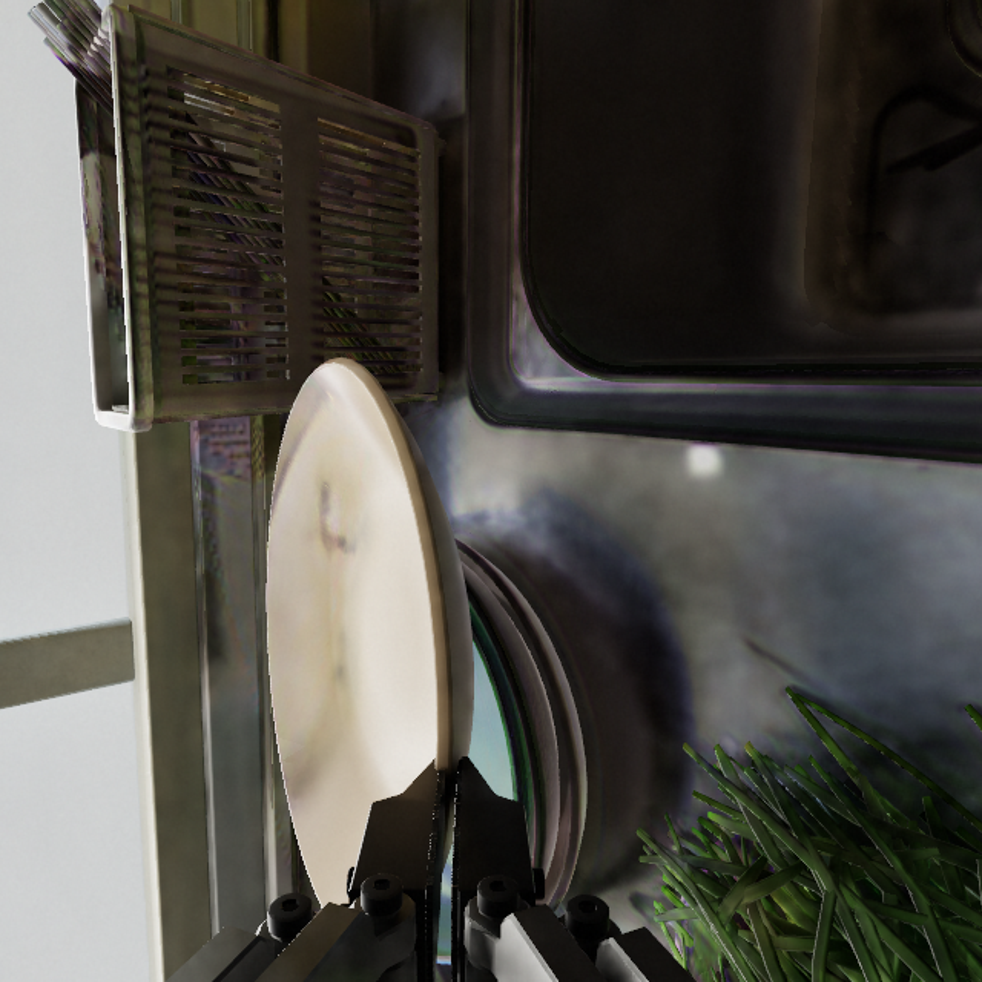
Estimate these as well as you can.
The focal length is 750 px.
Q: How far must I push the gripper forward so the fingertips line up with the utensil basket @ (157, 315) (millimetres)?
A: 145 mm.
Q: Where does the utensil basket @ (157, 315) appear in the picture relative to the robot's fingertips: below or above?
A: Above.
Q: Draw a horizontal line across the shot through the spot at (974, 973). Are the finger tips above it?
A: Yes.
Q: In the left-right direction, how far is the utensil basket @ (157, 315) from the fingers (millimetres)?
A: Left: 126 mm.
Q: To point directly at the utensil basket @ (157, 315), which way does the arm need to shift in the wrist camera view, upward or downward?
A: Up.
